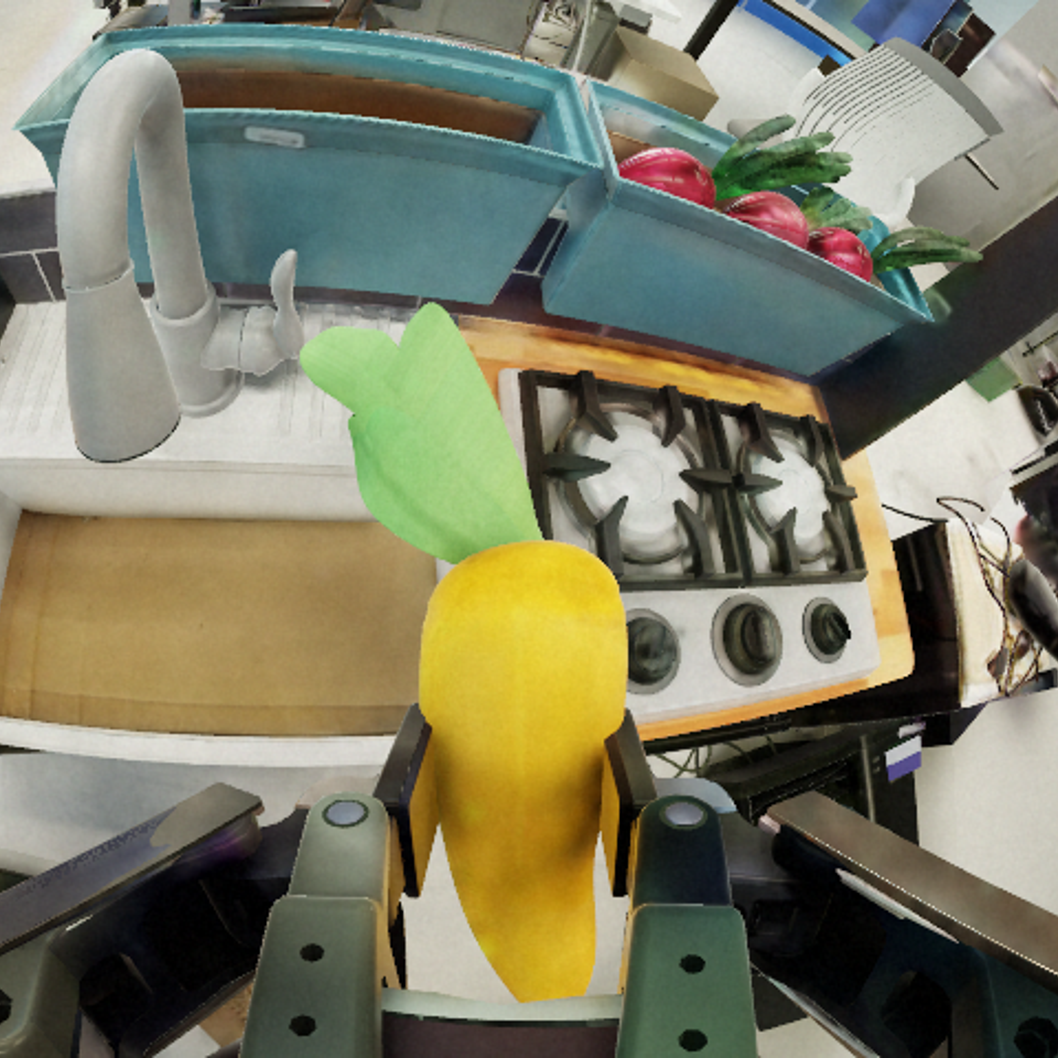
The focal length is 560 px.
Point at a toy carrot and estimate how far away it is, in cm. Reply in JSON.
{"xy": [516, 726], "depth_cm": 9.2}
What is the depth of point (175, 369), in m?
0.235
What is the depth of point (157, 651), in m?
0.296
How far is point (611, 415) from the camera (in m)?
0.355
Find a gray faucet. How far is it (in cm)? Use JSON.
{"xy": [128, 104], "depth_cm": 8.2}
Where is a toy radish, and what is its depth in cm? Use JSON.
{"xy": [657, 173], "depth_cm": 23.5}
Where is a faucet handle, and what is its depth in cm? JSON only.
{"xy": [258, 353], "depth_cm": 24.1}
